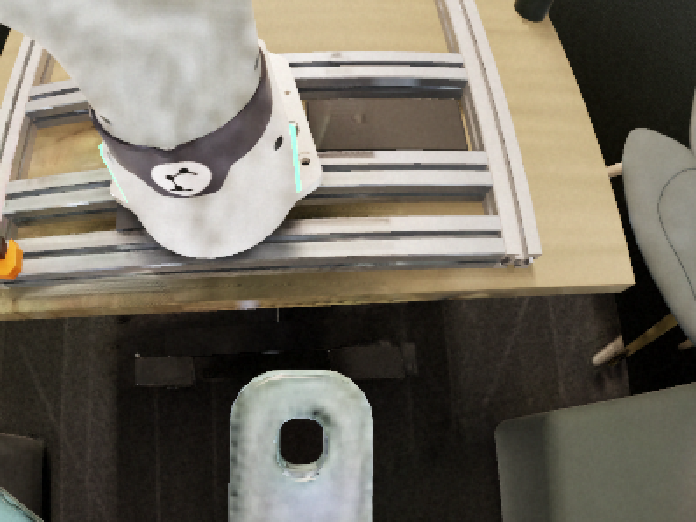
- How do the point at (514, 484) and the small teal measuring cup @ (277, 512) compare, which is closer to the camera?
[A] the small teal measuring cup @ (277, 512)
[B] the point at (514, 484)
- A
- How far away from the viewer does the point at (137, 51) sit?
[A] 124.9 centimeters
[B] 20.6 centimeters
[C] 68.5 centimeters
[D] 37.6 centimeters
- B
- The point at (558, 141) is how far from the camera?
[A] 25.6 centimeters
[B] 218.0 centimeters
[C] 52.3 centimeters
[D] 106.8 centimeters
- C
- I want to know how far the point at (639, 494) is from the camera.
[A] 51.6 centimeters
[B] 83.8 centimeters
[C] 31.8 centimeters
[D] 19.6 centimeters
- B
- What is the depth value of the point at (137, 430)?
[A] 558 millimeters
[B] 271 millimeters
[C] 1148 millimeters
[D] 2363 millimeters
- C
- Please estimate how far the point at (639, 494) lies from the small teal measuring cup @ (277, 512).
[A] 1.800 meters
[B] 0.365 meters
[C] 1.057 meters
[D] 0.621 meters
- C
